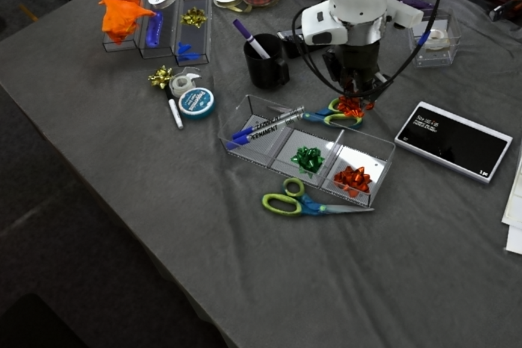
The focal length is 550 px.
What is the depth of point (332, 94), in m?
1.22
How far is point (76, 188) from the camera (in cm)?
202.4
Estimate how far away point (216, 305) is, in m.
0.94
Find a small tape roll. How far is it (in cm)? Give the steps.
Position in the image: (181, 79)
Opposite edges: (171, 91), (199, 70)
Size in the image = √((199 - 171)² + (91 - 70)²) = 35 px
Actual size ≈ 8.2 cm
Depth = focal length × actual size / size in the image = 550 × 8.2 / 35 = 128.9 cm
